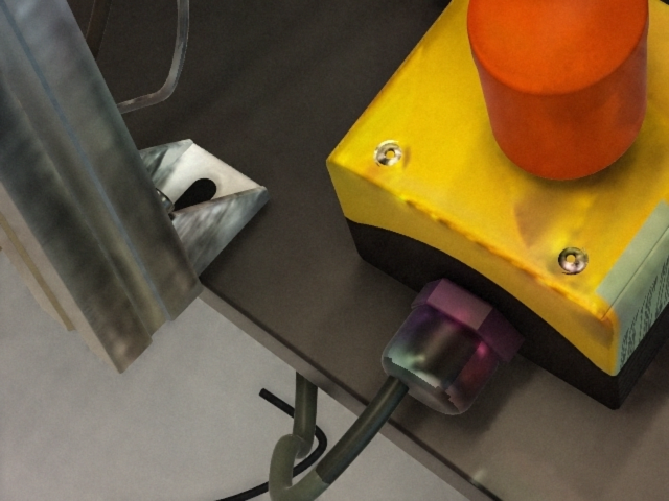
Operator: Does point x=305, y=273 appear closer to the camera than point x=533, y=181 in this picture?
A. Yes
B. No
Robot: B
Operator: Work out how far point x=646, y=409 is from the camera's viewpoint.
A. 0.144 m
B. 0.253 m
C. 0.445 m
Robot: C
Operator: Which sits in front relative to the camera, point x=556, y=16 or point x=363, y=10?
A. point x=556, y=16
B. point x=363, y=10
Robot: A
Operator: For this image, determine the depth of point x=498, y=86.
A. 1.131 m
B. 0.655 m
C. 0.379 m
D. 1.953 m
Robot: C
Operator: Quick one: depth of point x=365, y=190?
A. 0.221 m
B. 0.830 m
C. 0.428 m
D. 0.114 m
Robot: C
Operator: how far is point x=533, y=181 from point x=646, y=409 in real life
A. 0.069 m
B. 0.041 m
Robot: A
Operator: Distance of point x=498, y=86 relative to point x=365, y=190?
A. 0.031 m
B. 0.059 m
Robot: B
